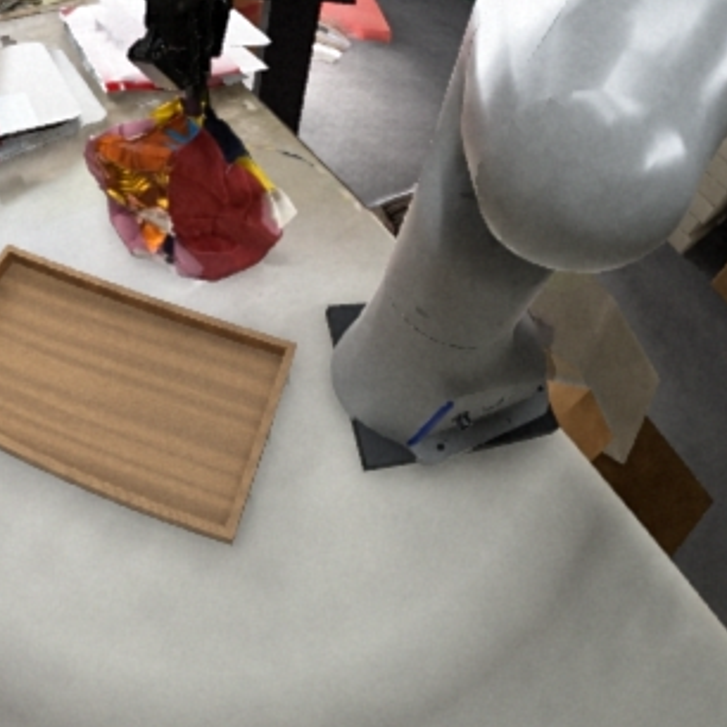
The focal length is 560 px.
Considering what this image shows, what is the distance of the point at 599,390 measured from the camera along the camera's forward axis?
0.920 metres

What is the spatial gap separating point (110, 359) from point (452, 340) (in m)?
0.304

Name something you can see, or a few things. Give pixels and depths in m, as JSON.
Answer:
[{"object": "flattened box", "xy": [1, 91], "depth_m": 0.571}, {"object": "colourful crumpled sheet", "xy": [174, 181], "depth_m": 0.471}]

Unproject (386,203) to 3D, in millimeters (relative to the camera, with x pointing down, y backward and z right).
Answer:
(-279, -950, 41)

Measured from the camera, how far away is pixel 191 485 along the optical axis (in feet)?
1.444

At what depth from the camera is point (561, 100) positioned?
17.1 cm

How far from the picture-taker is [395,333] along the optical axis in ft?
1.355

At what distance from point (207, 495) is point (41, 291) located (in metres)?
0.264

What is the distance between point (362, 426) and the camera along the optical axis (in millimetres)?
497

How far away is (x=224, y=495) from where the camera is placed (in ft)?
1.455

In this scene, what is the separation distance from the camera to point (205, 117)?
449 mm

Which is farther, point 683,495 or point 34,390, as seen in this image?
point 683,495

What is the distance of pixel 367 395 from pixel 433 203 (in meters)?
0.196

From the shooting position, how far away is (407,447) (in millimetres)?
494

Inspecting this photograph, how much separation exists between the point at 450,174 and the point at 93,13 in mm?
787

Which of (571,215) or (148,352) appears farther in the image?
(148,352)

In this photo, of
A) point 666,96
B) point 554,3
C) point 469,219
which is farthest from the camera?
point 469,219

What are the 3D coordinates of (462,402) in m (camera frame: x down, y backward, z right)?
(0.033, -0.454, 0.080)
